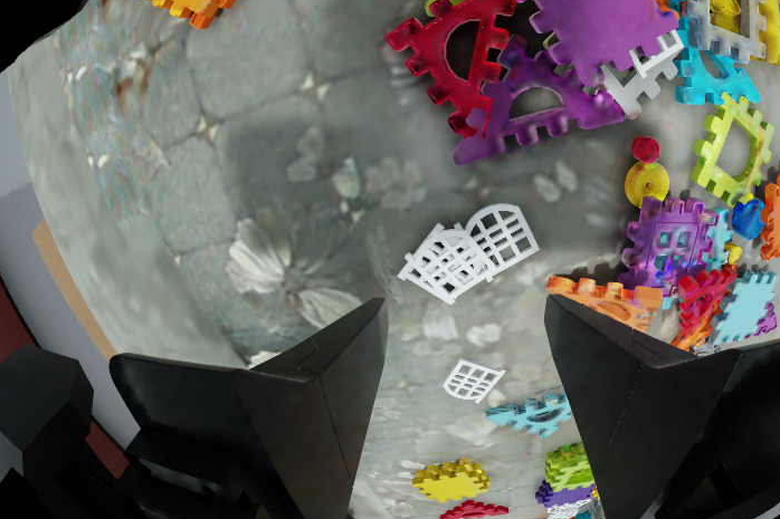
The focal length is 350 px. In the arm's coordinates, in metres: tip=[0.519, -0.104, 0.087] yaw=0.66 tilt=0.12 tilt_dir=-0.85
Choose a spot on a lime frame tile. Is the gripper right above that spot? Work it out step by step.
Lime frame tile: pixel (760, 135)
Where the gripper would land: (458, 243)
Error right in the image ≈ 0.161 m
Error up in the image ≈ 0.067 m
Image right, in the arm's axes = (cos(yaw), sin(yaw)) = (cos(0.66), sin(0.66)) = (0.790, 0.613)
Image up, in the arm's axes = (-sin(yaw), cos(yaw)) = (-0.613, 0.790)
Move = error right * image right + error up * image up = 0.161 * (0.790, 0.613) + 0.067 * (-0.613, 0.790) = (0.086, 0.152) m
New position = tip + move = (0.519, -0.104) + (0.086, 0.152) = (0.605, 0.048) m
Distance to move = sqrt(0.086^2 + 0.152^2) = 0.175 m
Lined up (within 0.02 m)? 0.175 >= 0.02, so no
